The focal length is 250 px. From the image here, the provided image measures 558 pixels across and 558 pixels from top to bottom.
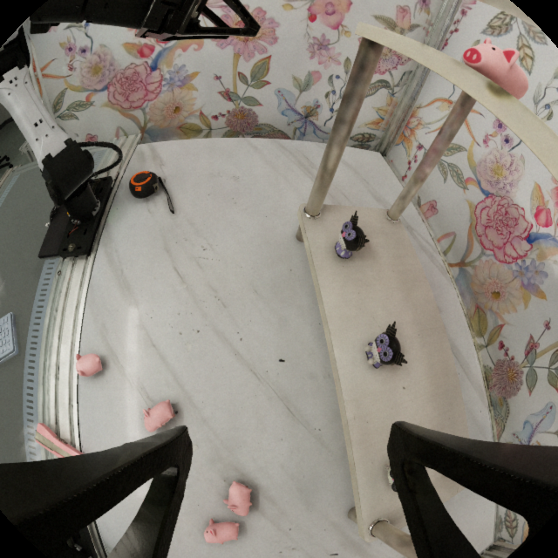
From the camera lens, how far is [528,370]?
286 millimetres

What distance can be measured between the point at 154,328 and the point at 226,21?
2.089 feet

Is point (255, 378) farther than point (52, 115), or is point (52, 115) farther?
point (52, 115)

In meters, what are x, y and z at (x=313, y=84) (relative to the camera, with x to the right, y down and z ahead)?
(0.089, -0.504, 0.505)

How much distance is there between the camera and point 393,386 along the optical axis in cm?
26.9

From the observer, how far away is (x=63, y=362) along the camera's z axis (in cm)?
26.4

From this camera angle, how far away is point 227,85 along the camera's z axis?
48.4 centimetres

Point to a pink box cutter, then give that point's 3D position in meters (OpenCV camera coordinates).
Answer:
(51,438), at (-0.320, 0.223, 0.192)

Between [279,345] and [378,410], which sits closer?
[378,410]

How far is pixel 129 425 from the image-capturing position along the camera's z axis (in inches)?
9.78

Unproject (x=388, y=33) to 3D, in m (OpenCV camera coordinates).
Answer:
(0.085, -0.192, 0.113)

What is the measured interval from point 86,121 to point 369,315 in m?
0.826

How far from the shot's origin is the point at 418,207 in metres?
0.583

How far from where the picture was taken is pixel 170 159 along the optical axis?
495mm

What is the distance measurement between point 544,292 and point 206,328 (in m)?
0.591

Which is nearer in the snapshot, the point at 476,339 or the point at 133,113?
the point at 476,339

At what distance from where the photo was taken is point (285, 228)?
442 millimetres

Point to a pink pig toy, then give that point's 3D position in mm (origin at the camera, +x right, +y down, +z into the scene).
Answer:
(219,534), at (-71, 305, 179)

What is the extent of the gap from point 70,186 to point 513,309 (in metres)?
0.819
